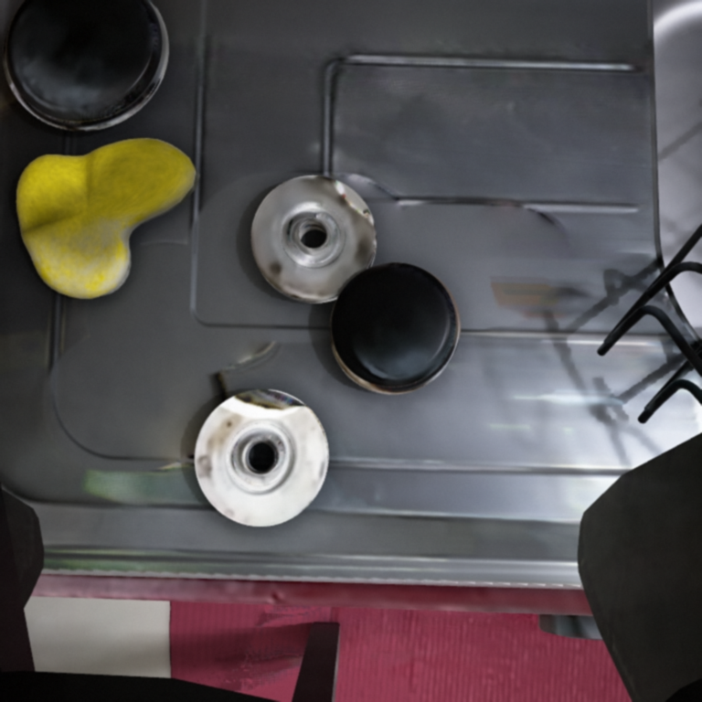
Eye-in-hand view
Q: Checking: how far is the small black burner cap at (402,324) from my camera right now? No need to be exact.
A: 41 centimeters or so.
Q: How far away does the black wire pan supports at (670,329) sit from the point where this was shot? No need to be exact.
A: The camera is 36 centimeters from the black wire pan supports at (670,329).
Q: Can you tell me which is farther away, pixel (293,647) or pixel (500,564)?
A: Probably pixel (293,647).
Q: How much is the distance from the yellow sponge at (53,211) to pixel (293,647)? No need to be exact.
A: Roughly 95 centimeters.
